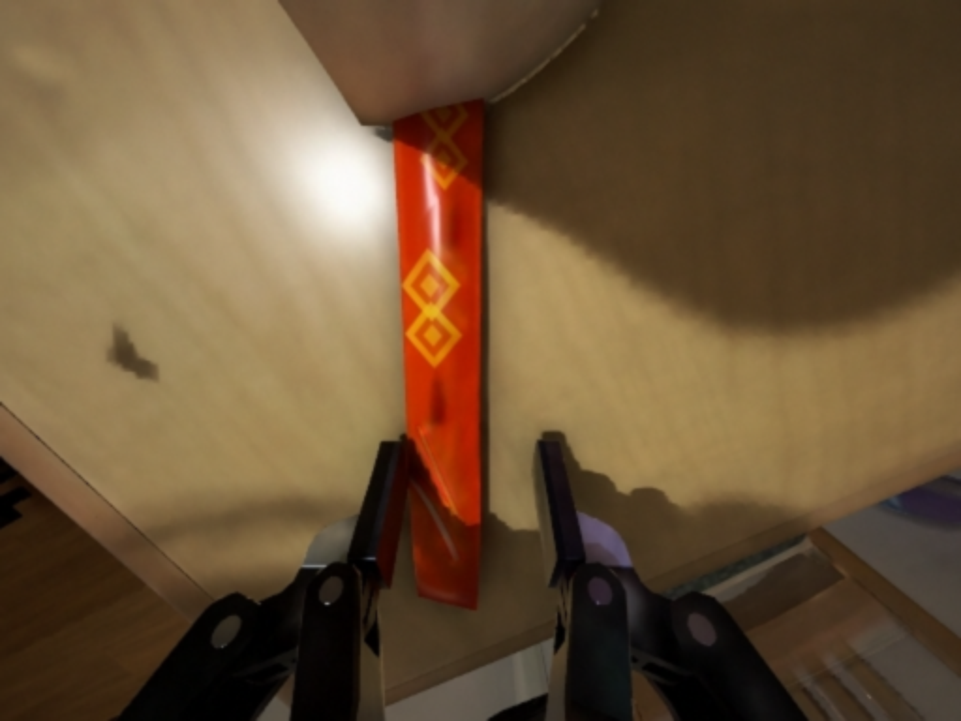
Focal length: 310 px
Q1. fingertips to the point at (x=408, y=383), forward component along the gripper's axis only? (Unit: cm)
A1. Roughly 0.8 cm ahead of the tips.

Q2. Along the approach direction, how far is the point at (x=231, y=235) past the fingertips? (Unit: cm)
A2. 2.9 cm from the fingertips.

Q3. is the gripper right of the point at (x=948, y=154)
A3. no

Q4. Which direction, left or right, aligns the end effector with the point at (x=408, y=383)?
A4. Left, that's it.

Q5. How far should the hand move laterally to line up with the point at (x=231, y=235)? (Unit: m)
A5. About 0.073 m left.

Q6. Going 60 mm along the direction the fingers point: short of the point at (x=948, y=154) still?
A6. no

